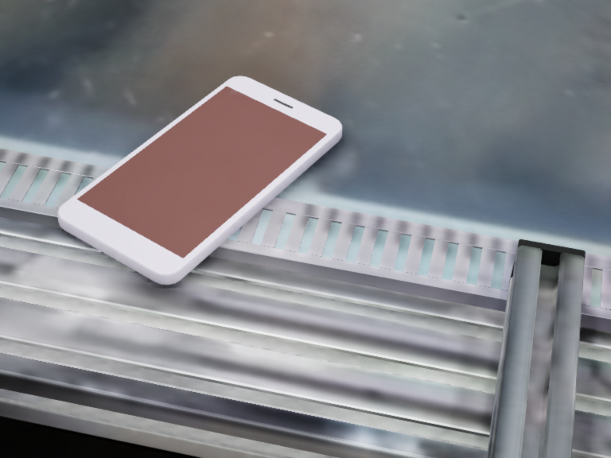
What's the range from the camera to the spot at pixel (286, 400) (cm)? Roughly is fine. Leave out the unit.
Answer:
53
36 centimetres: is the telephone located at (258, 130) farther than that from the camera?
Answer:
yes
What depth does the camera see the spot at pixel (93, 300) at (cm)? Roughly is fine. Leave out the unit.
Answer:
56
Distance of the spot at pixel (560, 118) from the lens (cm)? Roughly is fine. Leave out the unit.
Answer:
67
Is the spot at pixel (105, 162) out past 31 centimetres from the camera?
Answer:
yes
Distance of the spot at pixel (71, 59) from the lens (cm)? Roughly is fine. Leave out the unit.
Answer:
68
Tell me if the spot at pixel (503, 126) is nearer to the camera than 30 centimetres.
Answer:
no
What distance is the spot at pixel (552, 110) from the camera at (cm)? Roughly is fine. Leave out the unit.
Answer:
67
